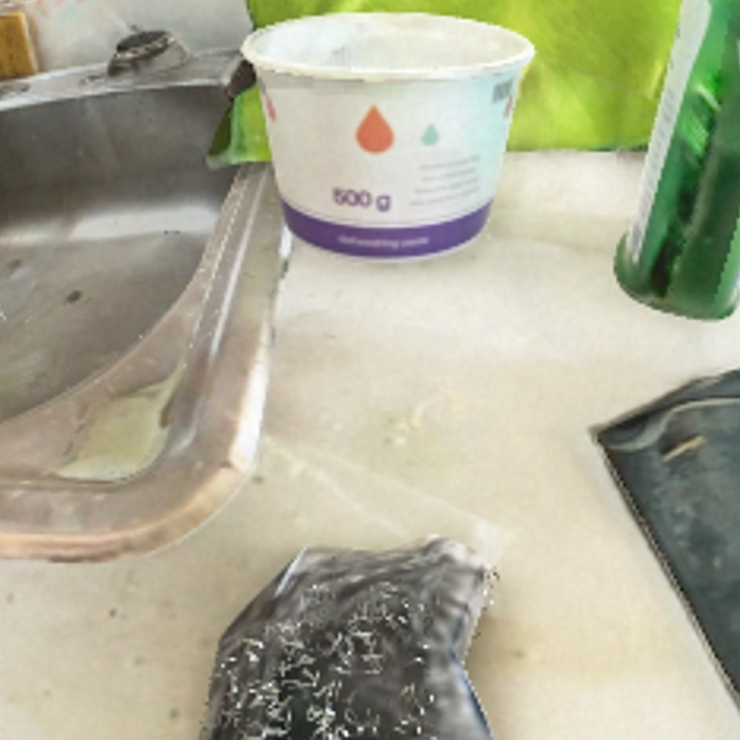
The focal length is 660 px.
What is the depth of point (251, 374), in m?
0.211
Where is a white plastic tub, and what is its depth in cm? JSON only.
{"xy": [377, 105], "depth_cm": 21.1}
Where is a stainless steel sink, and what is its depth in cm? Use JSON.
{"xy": [153, 406], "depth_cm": 20.9}
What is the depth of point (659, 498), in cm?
16.9
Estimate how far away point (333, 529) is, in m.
0.168
